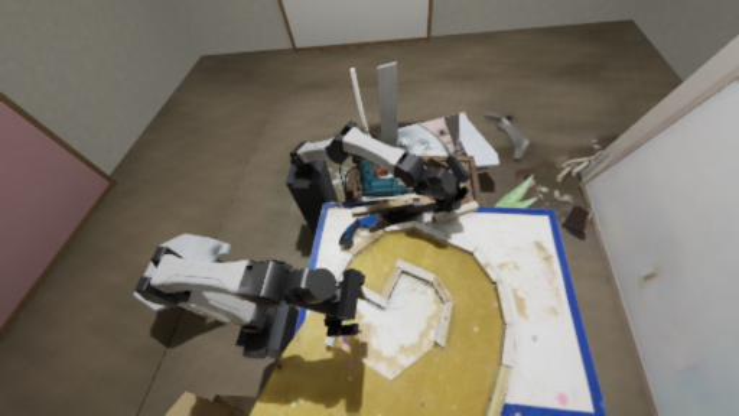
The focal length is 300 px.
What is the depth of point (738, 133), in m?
0.942
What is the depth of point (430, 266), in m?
0.995
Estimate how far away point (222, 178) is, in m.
2.295
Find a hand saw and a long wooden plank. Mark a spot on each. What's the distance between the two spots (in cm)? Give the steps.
Hand saw: at (377, 220), depth ~ 108.4 cm
Long wooden plank: at (401, 202), depth ~ 111.9 cm
Gap in the image plane ~ 11.0 cm
Depth gap = 111.9 - 108.4 = 3.5 cm
Total distance = sqrt(gap in the image plane**2 + depth gap**2) = sqrt(11.0**2 + 3.5**2) = 11.5 cm
